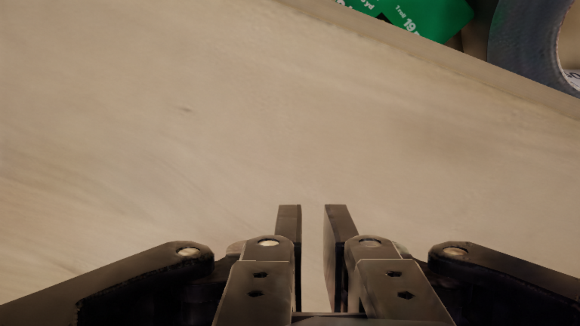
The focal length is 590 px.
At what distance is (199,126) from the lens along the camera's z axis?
230 mm

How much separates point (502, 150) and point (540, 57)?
117mm

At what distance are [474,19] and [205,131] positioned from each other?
0.19 m

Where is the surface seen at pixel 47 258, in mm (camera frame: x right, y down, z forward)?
(-108, 43, 263)

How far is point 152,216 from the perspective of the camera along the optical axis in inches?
9.91

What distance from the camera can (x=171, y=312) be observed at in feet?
0.45

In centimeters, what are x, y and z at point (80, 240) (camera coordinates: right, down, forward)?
(-9.2, 3.4, 25.8)

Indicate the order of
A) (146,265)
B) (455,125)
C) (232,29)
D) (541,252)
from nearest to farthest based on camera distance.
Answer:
(146,265)
(232,29)
(455,125)
(541,252)

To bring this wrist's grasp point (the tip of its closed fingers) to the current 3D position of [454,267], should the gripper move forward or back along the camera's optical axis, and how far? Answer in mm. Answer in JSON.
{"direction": "back", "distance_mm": 57}

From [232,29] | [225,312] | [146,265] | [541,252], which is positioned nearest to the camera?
[225,312]

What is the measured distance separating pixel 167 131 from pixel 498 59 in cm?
19.4

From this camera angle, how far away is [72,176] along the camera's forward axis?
24.1cm

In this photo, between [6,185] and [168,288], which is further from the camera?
[6,185]

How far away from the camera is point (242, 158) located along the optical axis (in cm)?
23.7

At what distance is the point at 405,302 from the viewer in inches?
3.71

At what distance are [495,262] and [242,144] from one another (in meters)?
0.13

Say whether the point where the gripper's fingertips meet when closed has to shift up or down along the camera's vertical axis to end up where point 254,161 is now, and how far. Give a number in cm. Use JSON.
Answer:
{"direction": "up", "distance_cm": 2.3}

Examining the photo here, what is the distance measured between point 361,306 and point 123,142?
5.89 inches

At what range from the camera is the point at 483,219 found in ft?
0.83

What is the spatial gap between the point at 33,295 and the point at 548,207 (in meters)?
0.21

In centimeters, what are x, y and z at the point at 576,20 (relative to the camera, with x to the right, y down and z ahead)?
(17.7, -8.8, 36.5)

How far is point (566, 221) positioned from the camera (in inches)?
10.00

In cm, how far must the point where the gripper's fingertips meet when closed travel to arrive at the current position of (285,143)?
6.0

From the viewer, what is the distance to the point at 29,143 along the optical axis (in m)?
0.23

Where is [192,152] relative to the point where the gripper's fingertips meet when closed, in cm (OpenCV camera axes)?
(-4.6, -2.6, 5.4)

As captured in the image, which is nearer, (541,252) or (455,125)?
(455,125)
